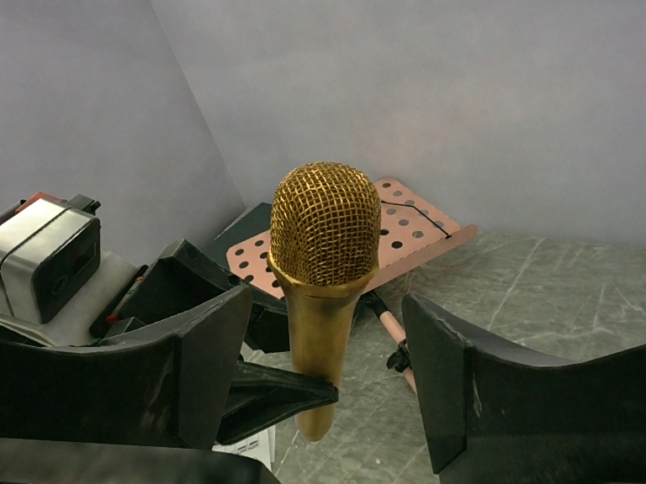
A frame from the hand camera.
From the viewpoint of this photo, the gold microphone at [334, 276] is 12.1cm away.
The front-to-back separation from the spot at [611, 339] back to the spot at [10, 129] is 10.2cm.
The depth of the spot at [614, 274] is 52.1cm.
The z-distance from the camera to the spot at [578, 44] is 43.8cm.
